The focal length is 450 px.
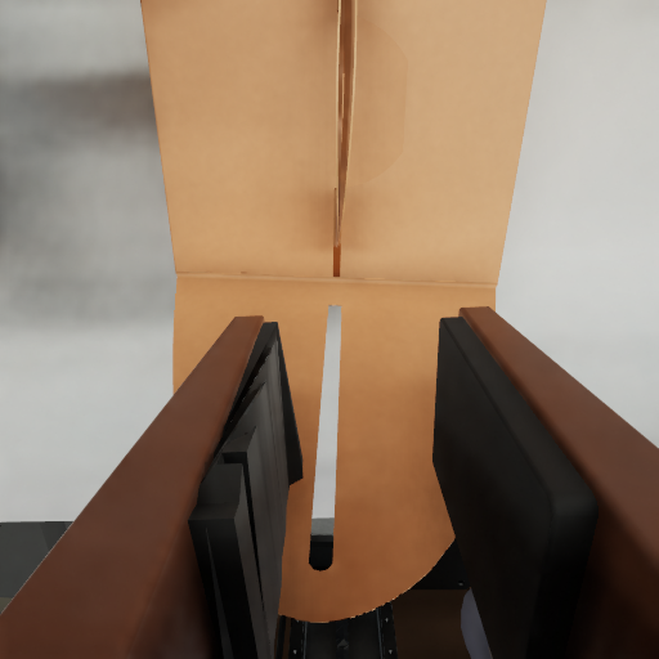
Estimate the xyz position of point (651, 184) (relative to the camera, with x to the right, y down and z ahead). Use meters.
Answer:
(0.143, -0.064, 0.198)

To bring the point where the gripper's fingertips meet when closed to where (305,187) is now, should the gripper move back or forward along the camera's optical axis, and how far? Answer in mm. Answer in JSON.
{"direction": "forward", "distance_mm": 54}

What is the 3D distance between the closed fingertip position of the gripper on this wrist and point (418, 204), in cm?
7.4

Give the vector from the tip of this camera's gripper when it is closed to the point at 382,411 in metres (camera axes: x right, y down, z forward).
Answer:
(0.006, 0.008, 0.029)

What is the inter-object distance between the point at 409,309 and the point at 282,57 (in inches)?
2.79

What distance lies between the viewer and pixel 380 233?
12.7 cm

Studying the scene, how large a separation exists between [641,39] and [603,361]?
0.473ft

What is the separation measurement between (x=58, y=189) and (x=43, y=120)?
0.093 feet

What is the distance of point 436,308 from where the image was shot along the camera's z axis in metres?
0.124

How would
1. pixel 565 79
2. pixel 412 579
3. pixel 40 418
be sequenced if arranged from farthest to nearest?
pixel 40 418 → pixel 565 79 → pixel 412 579

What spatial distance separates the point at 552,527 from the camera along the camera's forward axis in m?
0.030

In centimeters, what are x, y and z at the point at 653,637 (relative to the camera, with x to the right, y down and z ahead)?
(1.8, 1.7, 2.5)

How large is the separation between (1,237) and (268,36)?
17.6cm

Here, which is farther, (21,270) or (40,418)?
(40,418)

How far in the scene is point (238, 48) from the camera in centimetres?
10.9

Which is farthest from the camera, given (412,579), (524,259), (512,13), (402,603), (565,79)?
(402,603)

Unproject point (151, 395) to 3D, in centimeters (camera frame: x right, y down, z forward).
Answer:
(-9.8, 3.6, 24.5)

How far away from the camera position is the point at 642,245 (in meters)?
0.209

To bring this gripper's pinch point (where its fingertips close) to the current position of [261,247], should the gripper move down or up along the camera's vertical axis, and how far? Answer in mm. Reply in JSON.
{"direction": "up", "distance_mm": 34}

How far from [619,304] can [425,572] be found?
204 millimetres

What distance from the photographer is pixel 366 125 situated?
115 millimetres

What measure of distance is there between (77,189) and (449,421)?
0.208 m

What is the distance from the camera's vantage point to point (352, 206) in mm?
125

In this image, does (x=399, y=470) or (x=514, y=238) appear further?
(x=514, y=238)

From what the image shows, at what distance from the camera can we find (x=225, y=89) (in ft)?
0.369

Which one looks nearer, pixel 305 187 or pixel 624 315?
pixel 305 187

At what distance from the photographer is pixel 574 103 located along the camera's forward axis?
18.6cm
